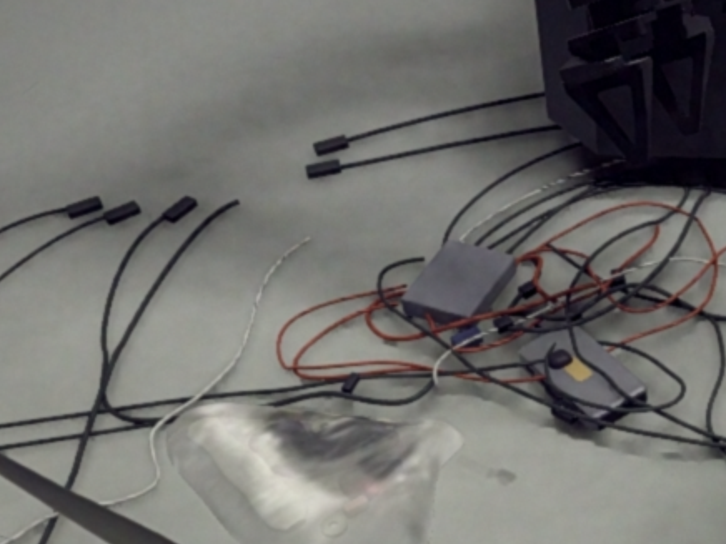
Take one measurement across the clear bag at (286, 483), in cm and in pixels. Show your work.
Physical size ~ 22.2 cm
Endpoints: (180, 475), (434, 495)
Size in pixels = sqrt((434 - 180)**2 + (495 - 475)**2) = 255 px
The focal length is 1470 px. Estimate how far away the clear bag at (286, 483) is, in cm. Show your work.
Depth = focal length * physical size / size in pixels = 1470 * 22.2 / 255 = 128.0 cm
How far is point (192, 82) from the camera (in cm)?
168.0
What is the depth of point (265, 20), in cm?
176.0
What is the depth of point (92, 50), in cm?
174.3
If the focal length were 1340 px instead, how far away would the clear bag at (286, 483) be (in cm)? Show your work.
Depth = focal length * physical size / size in pixels = 1340 * 22.2 / 255 = 116.7 cm
